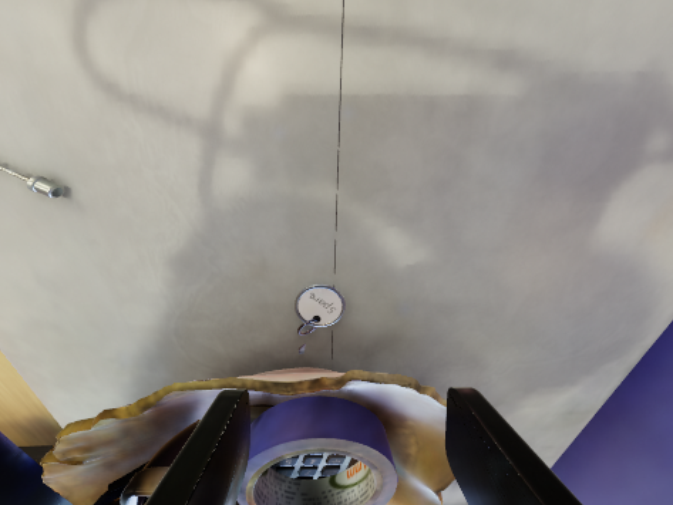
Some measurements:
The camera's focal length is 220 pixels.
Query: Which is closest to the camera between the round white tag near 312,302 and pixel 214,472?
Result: pixel 214,472
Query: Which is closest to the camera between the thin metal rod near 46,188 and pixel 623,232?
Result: thin metal rod near 46,188
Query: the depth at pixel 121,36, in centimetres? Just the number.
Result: 8.0
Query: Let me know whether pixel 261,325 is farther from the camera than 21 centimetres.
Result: no
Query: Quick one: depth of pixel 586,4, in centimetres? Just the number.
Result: 8.4
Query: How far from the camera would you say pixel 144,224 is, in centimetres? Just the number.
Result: 11.2
